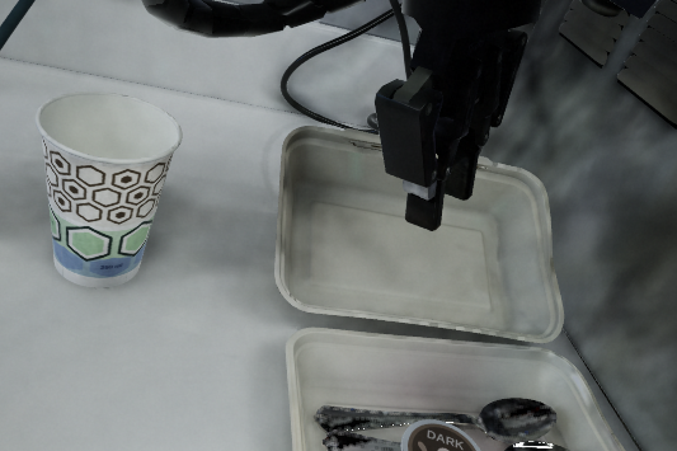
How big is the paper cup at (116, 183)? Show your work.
True size ≈ 13.3 cm
Edge pixels: (104, 91), (129, 280)
Size in the image = √((129 - 104)² + (280 - 91)²) = 191 px
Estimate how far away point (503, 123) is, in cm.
72.9
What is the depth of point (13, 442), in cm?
35.3
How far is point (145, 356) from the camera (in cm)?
42.7
